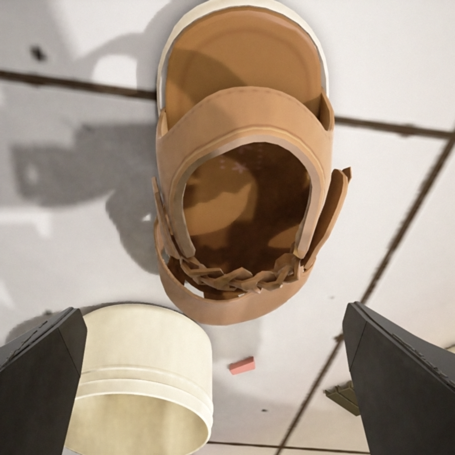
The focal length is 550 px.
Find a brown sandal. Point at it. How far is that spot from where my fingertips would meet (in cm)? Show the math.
Where the fingertips would meet: at (212, 299), depth: about 14.7 cm
Brown sandal: at (256, 104), depth: about 14.2 cm
Ahead = object depth - fingertip depth = 14.2 - 14.7 = -0.5 cm
Right of the fingertips: about 1.2 cm
Down from the fingertips: about -5.1 cm
Distance = sqrt(ahead^2 + right^2 + down^2) = sqrt((-0.5)^2 + 1.2^2 + (-5.1)^2) = 5.3 cm
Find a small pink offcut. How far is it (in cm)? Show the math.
Pixel: (250, 365)
Edges: (229, 370), (255, 362)
Size in the image = sqrt((255 - 229)^2 + (370 - 362)^2) = 27 px
True size: about 1.7 cm
Depth = focal length * true size / size in the image = 550 * 1.7 / 27 = 34.6 cm
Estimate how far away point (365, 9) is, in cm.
18.2
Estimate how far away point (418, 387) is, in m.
0.100
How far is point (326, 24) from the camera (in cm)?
18.6
